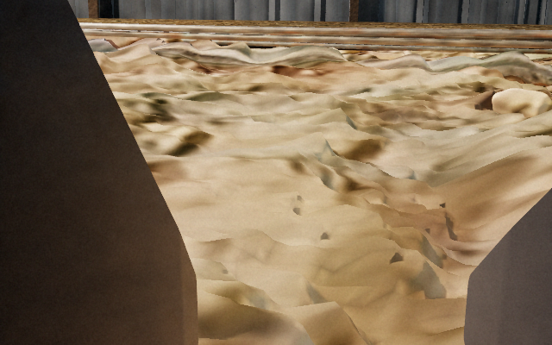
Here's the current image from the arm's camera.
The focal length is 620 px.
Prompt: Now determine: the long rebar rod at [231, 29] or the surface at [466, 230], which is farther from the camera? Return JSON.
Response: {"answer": "long rebar rod at [231, 29]"}

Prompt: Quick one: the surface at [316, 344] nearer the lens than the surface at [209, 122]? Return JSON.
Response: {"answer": true}

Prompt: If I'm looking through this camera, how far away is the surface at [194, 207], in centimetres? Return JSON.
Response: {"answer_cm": 26.3}

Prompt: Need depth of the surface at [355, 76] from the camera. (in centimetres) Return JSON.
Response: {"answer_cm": 65.3}

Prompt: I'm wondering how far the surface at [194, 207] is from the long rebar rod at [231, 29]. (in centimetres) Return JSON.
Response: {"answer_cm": 52.8}

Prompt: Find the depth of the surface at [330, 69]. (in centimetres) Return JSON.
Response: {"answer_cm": 69.1}

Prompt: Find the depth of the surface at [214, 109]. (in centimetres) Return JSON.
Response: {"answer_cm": 46.9}

